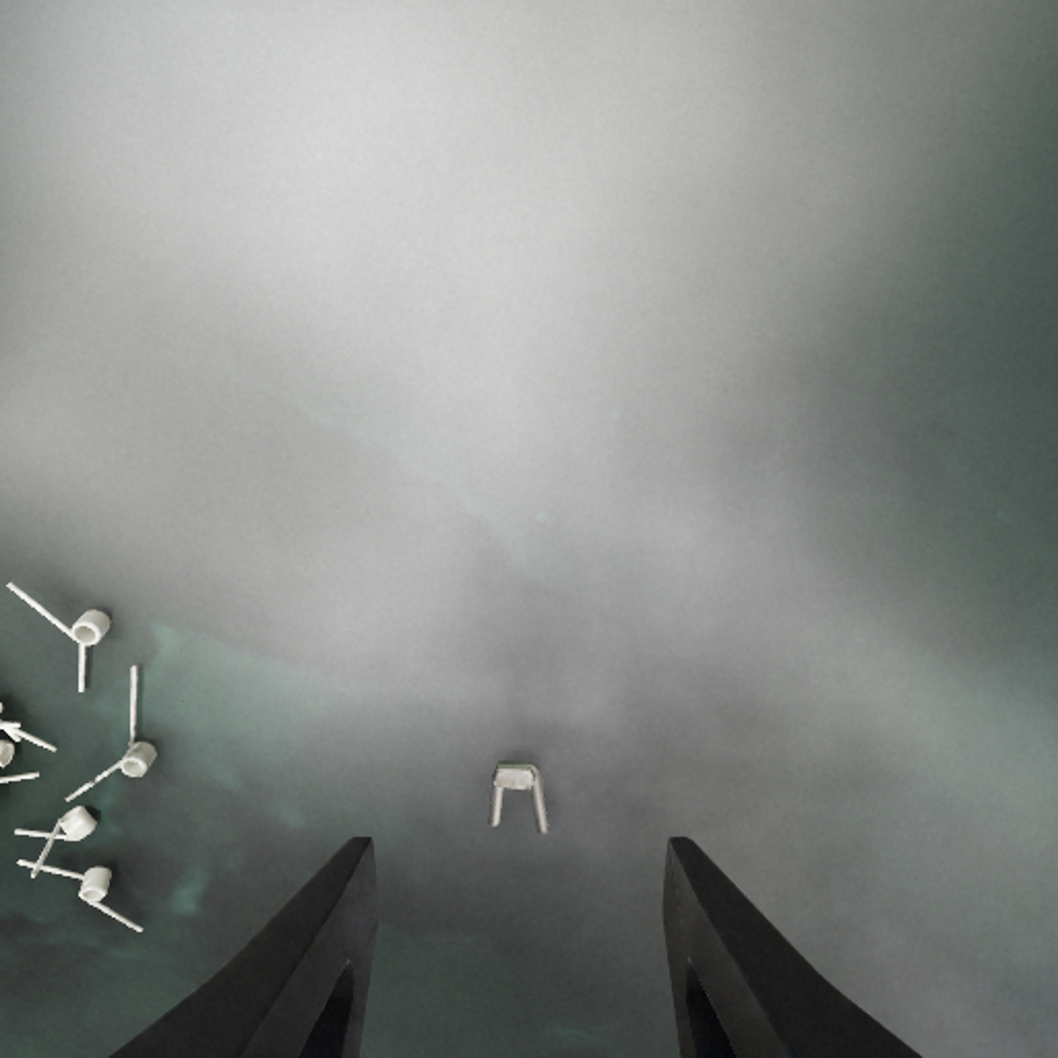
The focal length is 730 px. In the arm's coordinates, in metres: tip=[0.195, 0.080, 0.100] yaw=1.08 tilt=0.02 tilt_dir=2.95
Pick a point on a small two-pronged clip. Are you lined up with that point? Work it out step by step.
Small two-pronged clip: pixel (503, 773)
Where the gripper would land: (523, 731)
Gap right in the image ≈ -0.004 m
Gap up in the image ≈ -0.007 m
Image right, in the arm's axes = (cos(yaw), sin(yaw)) = (cos(1.08), sin(1.08)) = (0.471, 0.882)
Image up, in the arm's axes = (-sin(yaw), cos(yaw)) = (-0.882, 0.471)
Move = gap right × image right + gap up × image up = -0.004 × (0.471, 0.882) + (-0.007) × (-0.882, 0.471) = (0.004, -0.007) m
Goal = tip + move = (0.195, 0.080) + (0.004, -0.007) = (0.199, 0.073) m
Distance to move = √(0.004² + (-0.007)²) = 0.008 m
Lined up (within 0.02 m)? 0.008 < 0.02, so yes
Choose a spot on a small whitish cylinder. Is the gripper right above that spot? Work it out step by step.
Small whitish cylinder: pixel (145, 757)
Where the gripper would land: (523, 731)
Gap right in the image ≈ -0.068 m
Gap up in the image ≈ -0.002 m
Image right, in the arm's axes = (cos(yaw), sin(yaw)) = (cos(1.08), sin(1.08)) = (0.471, 0.882)
Image up, in the arm's axes = (-sin(yaw), cos(yaw)) = (-0.882, 0.471)
Move = gap right × image right + gap up × image up = -0.068 × (0.471, 0.882) + (-0.002) × (-0.882, 0.471) = (-0.030, -0.061) m
Goal = tip + move = (0.195, 0.080) + (-0.030, -0.061) = (0.165, 0.019) m
Distance to move = √((-0.030)² + (-0.061)²) = 0.068 m
Lined up (within 0.02 m)? 0.068 ≥ 0.02, so no
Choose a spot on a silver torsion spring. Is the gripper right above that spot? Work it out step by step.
Silver torsion spring: pixel (94, 881)
Where the gripper would land: (523, 731)
Gap right in the image ≈ -0.082 m
Gap up in the image ≈ -0.030 m
Image right, in the arm's axes = (cos(yaw), sin(yaw)) = (cos(1.08), sin(1.08)) = (0.471, 0.882)
Image up, in the arm's axes = (-sin(yaw), cos(yaw)) = (-0.882, 0.471)
Move = gap right × image right + gap up × image up = -0.082 × (0.471, 0.882) + (-0.030) × (-0.882, 0.471) = (-0.012, -0.086) m
Goal = tip + move = (0.195, 0.080) + (-0.012, -0.086) = (0.183, -0.006) m
Distance to move = √((-0.012)² + (-0.086)²) = 0.087 m
Lined up (within 0.02 m)? 0.087 ≥ 0.02, so no
